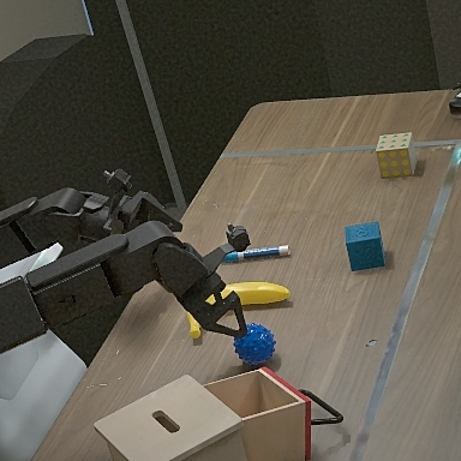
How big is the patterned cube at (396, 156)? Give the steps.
Actual span ≈ 7.7 cm
Edges: (394, 134), (398, 177)
Apparent span = √((398 − 394)² + (177 − 134)²) = 43 px
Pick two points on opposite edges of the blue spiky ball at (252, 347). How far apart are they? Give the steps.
Actual span ≈ 5.7 cm
Edges: (242, 358), (268, 330)
Apparent span = √((268 − 242)² + (358 − 330)²) = 38 px
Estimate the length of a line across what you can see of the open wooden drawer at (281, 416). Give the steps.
Actual span ≈ 14.3 cm
Edges: (256, 370), (305, 460)
Apparent span = √((305 − 256)² + (460 − 370)²) = 102 px
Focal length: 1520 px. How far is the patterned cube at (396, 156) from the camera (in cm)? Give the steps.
Depth = focal length × actual span ÷ apparent span = 1520 × 7.7 ÷ 43 = 272.2 cm
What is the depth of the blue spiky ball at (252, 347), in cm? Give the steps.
Depth = focal length × actual span ÷ apparent span = 1520 × 5.7 ÷ 38 = 228.0 cm
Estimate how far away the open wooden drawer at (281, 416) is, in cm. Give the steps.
Depth = focal length × actual span ÷ apparent span = 1520 × 14.3 ÷ 102 = 213.1 cm
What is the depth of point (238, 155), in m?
2.872
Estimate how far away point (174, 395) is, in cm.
202.4
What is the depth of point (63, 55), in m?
3.926
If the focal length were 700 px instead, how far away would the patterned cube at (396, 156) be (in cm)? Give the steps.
Depth = focal length × actual span ÷ apparent span = 700 × 7.7 ÷ 43 = 125.3 cm
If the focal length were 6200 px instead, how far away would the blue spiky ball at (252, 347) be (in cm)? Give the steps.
Depth = focal length × actual span ÷ apparent span = 6200 × 5.7 ÷ 38 = 930.0 cm
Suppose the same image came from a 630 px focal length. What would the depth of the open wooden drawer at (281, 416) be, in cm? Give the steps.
Depth = focal length × actual span ÷ apparent span = 630 × 14.3 ÷ 102 = 88.3 cm
